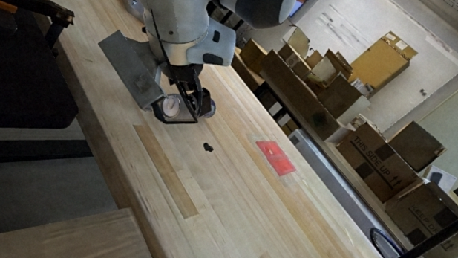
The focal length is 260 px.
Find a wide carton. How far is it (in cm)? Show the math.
Position in the image: (366, 157)
Opposite edges: (360, 176), (392, 149)
Size in the image = sqrt((392 - 360)**2 + (176 - 149)**2) = 42 px
True size ~ 25.0 cm
Distance from the camera = focal length * true size / size in the image = 260 * 25.0 / 42 = 154.8 cm
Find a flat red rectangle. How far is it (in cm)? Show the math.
Position in the image: (292, 172)
Opposite edges: (258, 133), (295, 182)
Size in the image = sqrt((295 - 258)**2 + (182 - 133)**2) = 61 px
True size ~ 19.4 cm
Distance from the camera = focal length * true size / size in the image = 260 * 19.4 / 61 = 82.7 cm
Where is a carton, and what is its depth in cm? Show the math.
Position in the image: (334, 102)
Opposite edges: (329, 112), (355, 87)
Size in the image = sqrt((355 - 329)**2 + (112 - 87)**2) = 36 px
True size ~ 20.2 cm
Distance from the camera = focal length * true size / size in the image = 260 * 20.2 / 36 = 145.9 cm
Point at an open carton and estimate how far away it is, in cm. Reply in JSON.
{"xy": [311, 64], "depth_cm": 204.2}
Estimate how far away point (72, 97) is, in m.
0.36
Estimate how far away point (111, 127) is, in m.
0.41
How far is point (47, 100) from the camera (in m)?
0.33
